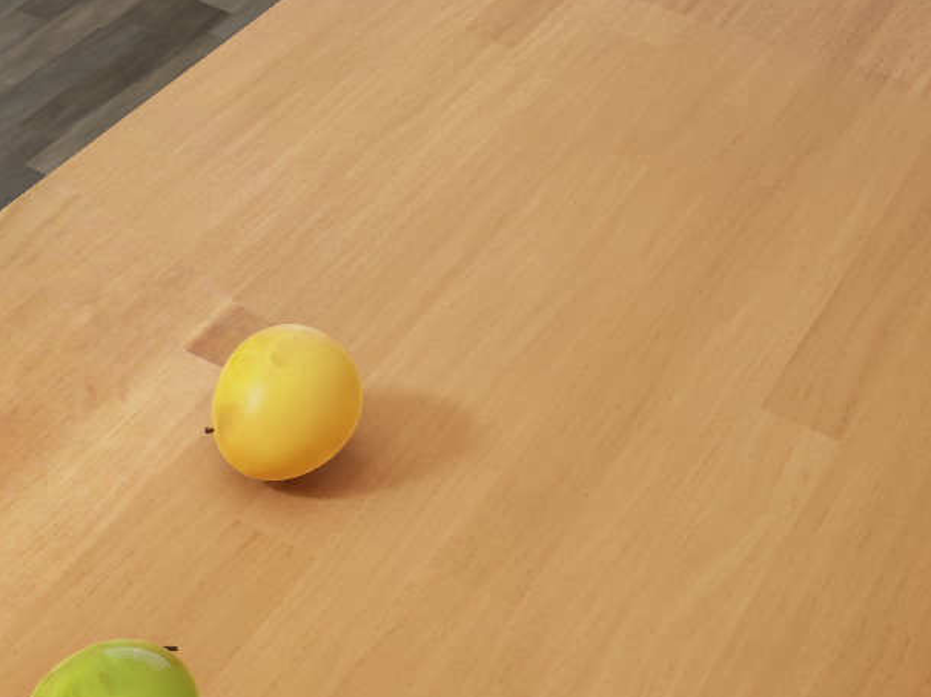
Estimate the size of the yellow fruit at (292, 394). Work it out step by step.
Actual span ≈ 8.2 cm
Edges: (227, 460), (340, 347)
Span in the image = √((340 - 227)² + (460 - 347)²) = 160 px
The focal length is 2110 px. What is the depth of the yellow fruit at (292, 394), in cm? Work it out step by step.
Distance = focal length × actual span / span in the image = 2110 × 8.2 / 160 = 108.1 cm
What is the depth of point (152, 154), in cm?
134.3
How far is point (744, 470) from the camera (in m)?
1.146
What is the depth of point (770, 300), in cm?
128.1
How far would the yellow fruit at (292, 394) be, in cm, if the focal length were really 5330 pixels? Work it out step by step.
Distance = focal length × actual span / span in the image = 5330 × 8.2 / 160 = 273.2 cm
